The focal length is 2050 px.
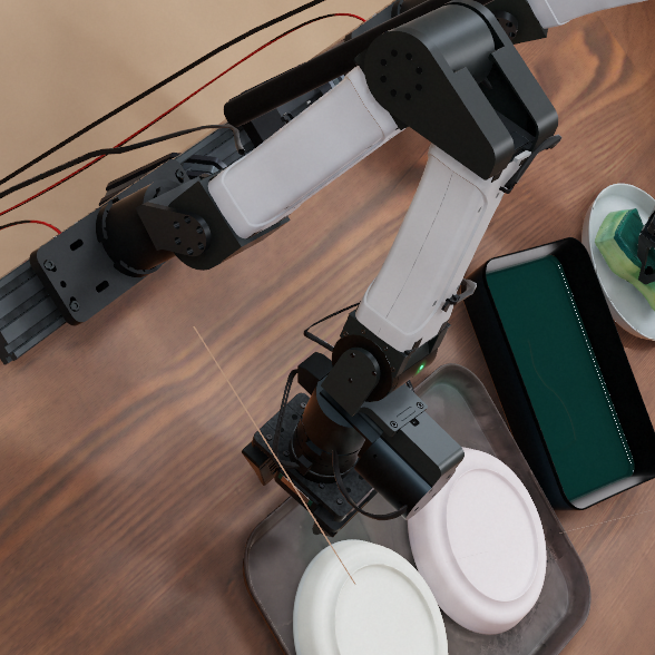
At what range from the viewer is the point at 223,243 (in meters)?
1.611

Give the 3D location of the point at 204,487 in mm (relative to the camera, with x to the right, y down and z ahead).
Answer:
(-106, 137, 1758)

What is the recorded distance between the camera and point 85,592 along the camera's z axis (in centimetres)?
163.5

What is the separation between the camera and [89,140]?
284.9cm

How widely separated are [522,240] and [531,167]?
96 millimetres

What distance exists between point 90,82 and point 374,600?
4.153ft

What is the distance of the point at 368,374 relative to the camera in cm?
157.0

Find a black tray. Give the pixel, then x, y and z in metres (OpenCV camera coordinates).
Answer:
(555, 379), at (0.236, 0.054, 2.132)

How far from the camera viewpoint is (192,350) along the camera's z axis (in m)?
1.796

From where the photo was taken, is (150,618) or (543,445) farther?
(543,445)

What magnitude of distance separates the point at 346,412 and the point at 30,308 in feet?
0.898

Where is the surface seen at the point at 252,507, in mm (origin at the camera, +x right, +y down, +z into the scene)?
(-66, 157, 1791)

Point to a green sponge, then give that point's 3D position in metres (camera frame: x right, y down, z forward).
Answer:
(612,237), at (0.310, -0.098, 2.238)

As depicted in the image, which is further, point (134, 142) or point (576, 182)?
point (134, 142)

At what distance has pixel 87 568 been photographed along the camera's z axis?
5.392 feet

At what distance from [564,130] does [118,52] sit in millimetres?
874

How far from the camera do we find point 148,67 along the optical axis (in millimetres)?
2975

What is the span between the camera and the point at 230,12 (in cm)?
313.4

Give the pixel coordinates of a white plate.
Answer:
(381, 621)

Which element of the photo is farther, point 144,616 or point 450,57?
point 144,616
